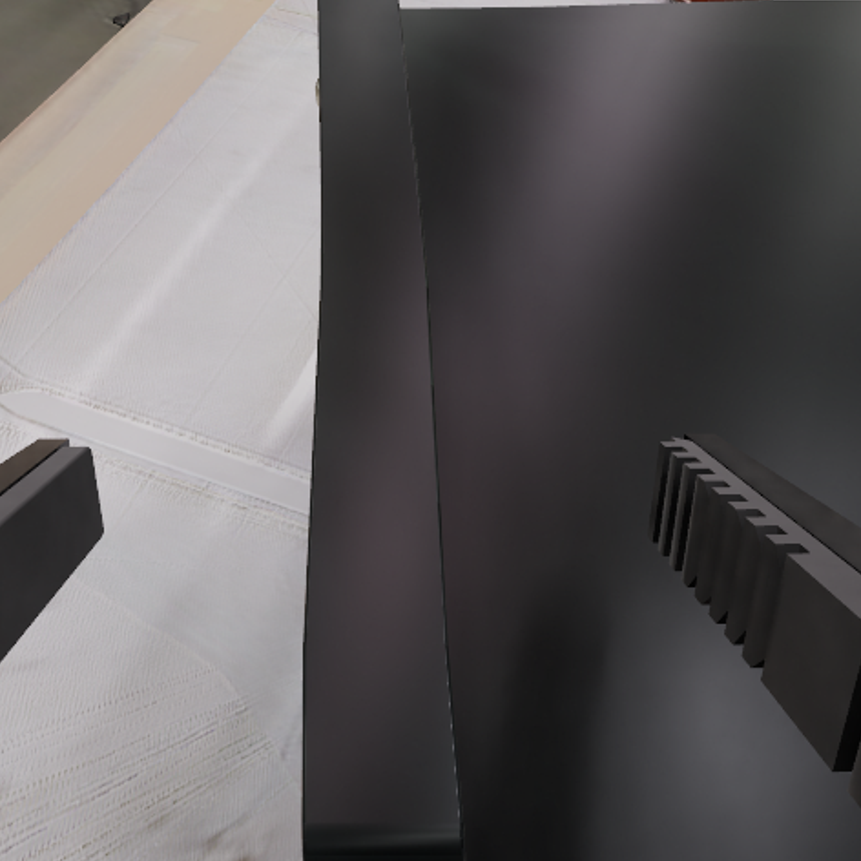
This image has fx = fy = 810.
The in-plane displacement between the gripper axis and the spot at (x=227, y=619) amounts to 5.3 centimeters to the left and 10.2 centimeters down.
The gap from the gripper tips to the spot at (x=192, y=166) is around 37.2 centimeters.
Measured from the fingertips, the spot at (x=362, y=115) is 6.3 centimeters away.
Projected onto the approach axis, the distance from the fingertips to the spot at (x=227, y=619) comes to 15.4 centimeters.
